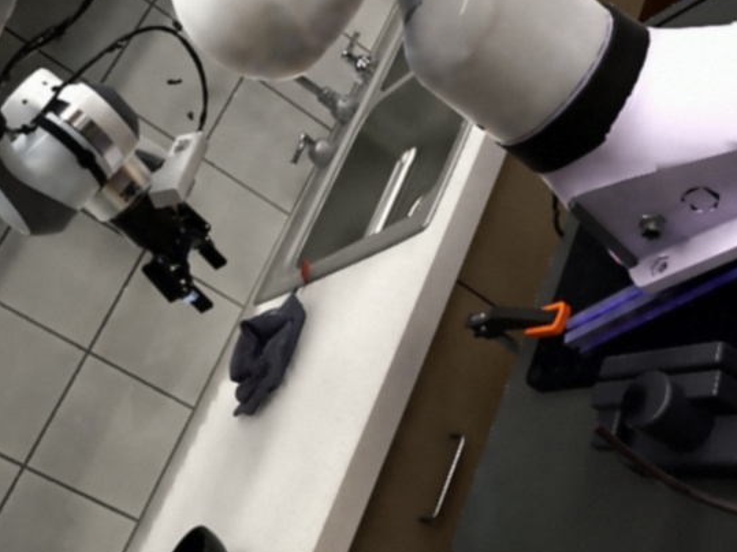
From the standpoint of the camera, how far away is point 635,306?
0.627 meters

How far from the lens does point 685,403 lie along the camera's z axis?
0.517 m

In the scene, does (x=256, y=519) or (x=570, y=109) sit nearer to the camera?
(x=570, y=109)

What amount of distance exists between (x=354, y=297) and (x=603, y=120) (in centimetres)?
57.8

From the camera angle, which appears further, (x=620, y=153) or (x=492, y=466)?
(x=492, y=466)

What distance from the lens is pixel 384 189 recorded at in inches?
60.96

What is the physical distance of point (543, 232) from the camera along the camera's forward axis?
3.589 feet

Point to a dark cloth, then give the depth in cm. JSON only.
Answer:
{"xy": [271, 342], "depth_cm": 115.0}

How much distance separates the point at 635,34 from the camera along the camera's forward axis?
1.865ft

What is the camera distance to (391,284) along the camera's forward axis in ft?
3.340

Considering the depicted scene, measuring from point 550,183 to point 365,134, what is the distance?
0.968 m

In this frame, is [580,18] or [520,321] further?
[520,321]

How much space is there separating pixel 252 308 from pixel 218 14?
103.3cm

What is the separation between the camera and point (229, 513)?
1053mm

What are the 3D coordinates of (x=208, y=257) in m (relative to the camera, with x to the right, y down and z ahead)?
(-0.217, -0.025, 1.161)

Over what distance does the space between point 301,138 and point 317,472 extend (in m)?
0.784

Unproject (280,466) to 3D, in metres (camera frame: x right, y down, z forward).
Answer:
(-0.103, 0.224, 0.997)

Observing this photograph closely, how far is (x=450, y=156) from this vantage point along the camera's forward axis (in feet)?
3.507
